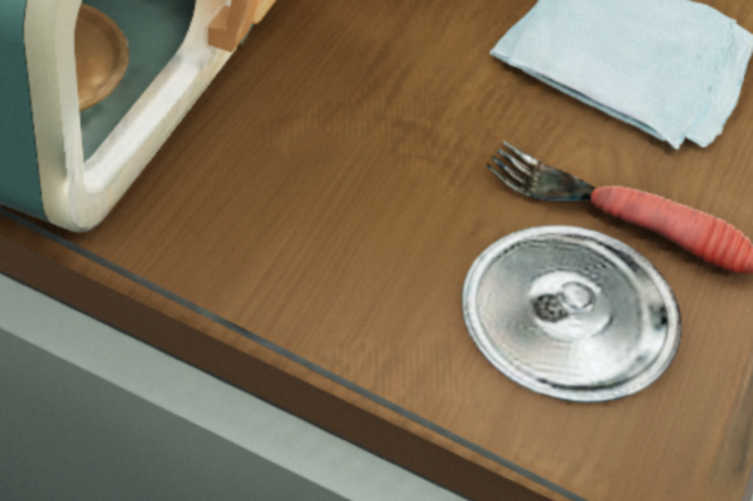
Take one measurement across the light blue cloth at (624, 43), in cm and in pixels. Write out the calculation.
Actual size ~ 11.4 cm
Edge pixels: (538, 0), (737, 100)
Apparent size = sqrt((737 - 538)**2 + (100 - 0)**2) = 223 px
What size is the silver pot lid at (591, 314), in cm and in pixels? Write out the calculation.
Actual size ~ 9.6 cm
Edge pixels: (463, 314), (680, 314)
Apparent size = 680 - 463 = 217 px
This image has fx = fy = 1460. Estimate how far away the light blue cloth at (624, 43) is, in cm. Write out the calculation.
Depth = focal length * actual size / apparent size = 1460 * 11.4 / 223 = 74.6 cm
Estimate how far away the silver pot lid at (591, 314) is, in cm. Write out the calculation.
Depth = focal length * actual size / apparent size = 1460 * 9.6 / 217 = 64.6 cm
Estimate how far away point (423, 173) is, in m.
0.672
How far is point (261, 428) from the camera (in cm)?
59.7
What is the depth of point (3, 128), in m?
0.553
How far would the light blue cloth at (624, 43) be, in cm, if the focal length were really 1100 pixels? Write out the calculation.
Depth = focal length * actual size / apparent size = 1100 * 11.4 / 223 = 56.2 cm
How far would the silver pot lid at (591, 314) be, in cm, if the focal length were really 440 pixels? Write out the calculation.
Depth = focal length * actual size / apparent size = 440 * 9.6 / 217 = 19.5 cm
